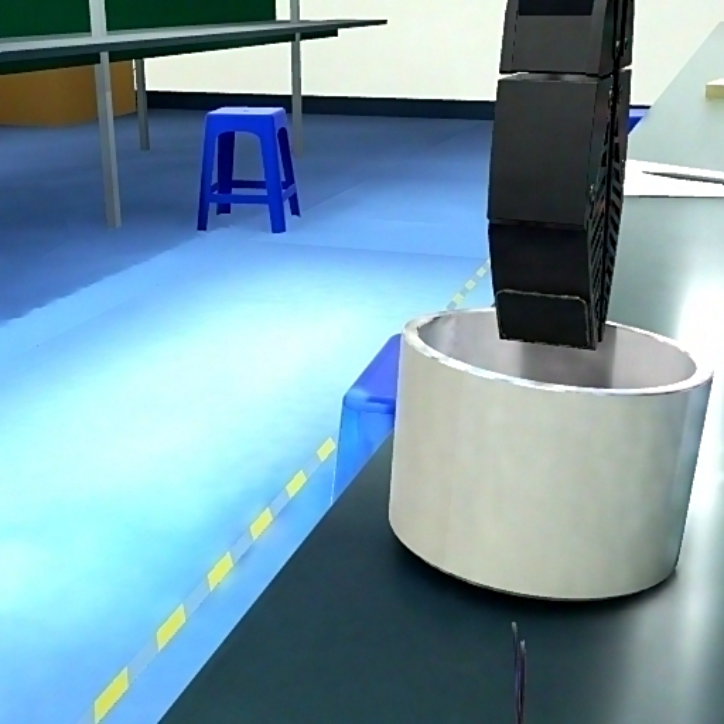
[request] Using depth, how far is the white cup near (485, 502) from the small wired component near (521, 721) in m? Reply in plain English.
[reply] About 0.082 meters.
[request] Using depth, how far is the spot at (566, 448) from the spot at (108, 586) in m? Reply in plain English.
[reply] About 1.543 meters.
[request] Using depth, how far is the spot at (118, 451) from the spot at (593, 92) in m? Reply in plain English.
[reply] About 2.049 meters.
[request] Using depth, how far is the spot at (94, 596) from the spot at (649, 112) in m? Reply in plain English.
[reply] About 1.110 meters.
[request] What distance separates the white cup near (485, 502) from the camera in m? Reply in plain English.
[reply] It's about 0.288 meters away.
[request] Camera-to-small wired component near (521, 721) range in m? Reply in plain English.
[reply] It's roughly 0.213 meters from the lens.
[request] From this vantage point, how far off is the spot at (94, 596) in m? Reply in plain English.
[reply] Depth: 1.685 meters.
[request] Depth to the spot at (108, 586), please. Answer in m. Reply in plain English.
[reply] 1.713 meters, roughly.
